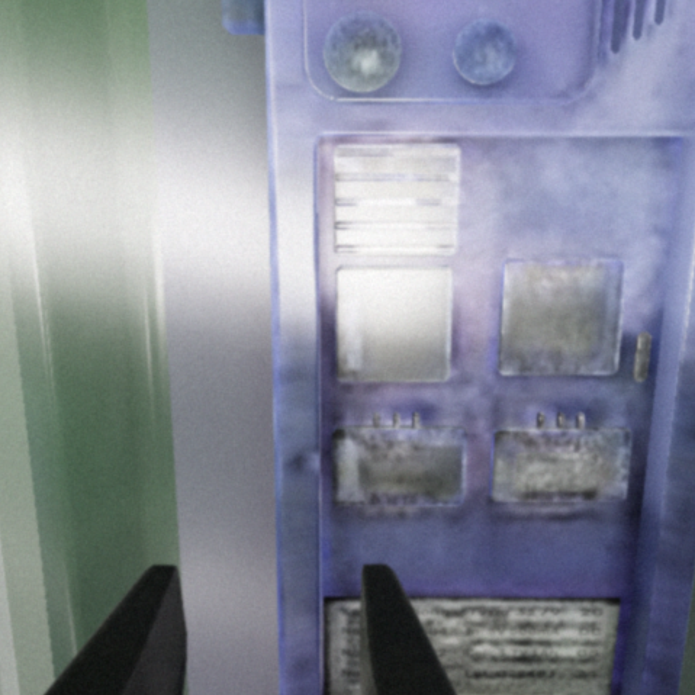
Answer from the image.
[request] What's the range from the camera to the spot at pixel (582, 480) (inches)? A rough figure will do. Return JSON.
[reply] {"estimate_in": 4}
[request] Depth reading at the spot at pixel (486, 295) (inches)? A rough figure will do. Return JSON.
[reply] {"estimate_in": 4}
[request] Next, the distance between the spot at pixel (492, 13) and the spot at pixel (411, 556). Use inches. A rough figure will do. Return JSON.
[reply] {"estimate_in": 3}
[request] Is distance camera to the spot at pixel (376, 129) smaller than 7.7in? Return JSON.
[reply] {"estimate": true}
